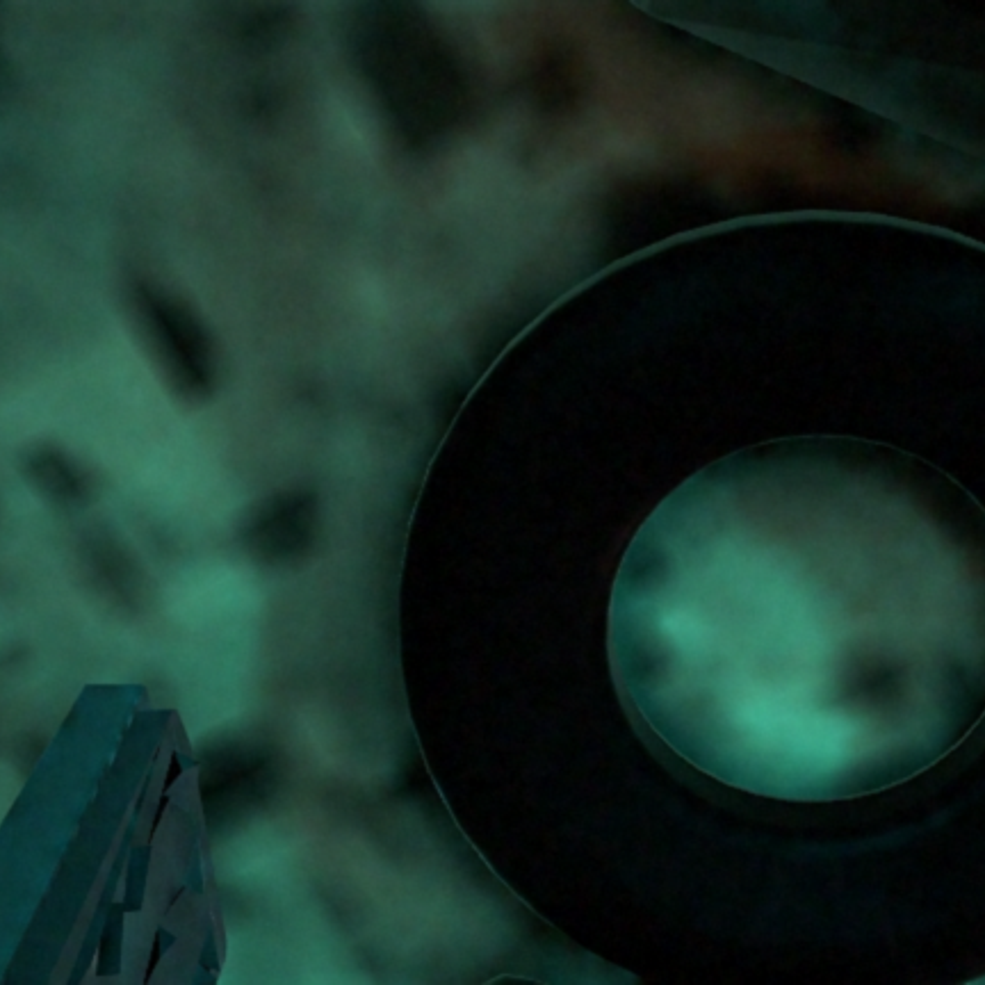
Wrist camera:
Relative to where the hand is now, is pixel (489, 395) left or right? For pixel (489, 395), it's left.
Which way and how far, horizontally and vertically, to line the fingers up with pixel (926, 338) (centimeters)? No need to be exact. I'd say 1 cm to the right and 2 cm up.
